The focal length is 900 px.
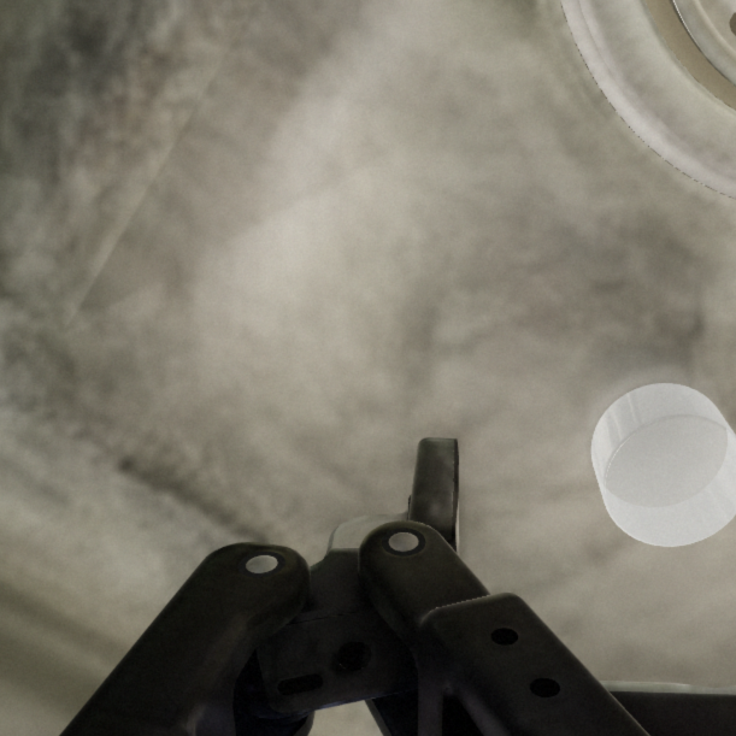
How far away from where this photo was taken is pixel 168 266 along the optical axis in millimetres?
187

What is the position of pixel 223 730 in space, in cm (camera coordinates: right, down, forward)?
(-1.5, 3.9, 9.7)

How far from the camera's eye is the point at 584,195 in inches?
6.82

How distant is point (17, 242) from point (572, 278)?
0.355 feet

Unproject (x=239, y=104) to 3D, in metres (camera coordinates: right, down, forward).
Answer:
(-0.023, -0.048, 0.174)

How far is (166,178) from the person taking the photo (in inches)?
7.10

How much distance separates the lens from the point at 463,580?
111mm

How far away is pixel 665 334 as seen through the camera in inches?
7.10

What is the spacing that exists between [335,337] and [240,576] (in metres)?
0.081

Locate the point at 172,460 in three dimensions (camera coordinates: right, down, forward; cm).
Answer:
(-4.1, 2.0, 20.0)

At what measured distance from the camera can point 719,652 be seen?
0.670 ft

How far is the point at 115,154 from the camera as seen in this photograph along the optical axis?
0.179 meters

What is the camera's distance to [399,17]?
16.6cm

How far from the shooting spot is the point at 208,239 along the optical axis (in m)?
0.184

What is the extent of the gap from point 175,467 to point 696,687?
13.1cm
